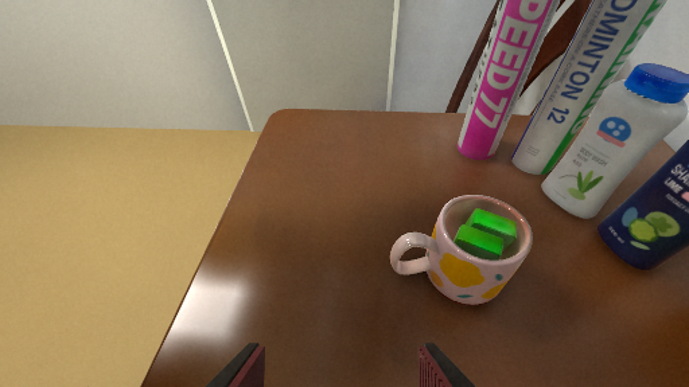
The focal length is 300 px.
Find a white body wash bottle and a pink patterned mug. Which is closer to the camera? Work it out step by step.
White body wash bottle: at (610, 139), depth ≈ 36.9 cm
Pink patterned mug: at (471, 288), depth ≈ 32.7 cm
Depths: 32.7 < 36.9
Closer to the camera: pink patterned mug
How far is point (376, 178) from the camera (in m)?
0.519
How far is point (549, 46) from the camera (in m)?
0.693
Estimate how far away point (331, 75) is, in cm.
157.9
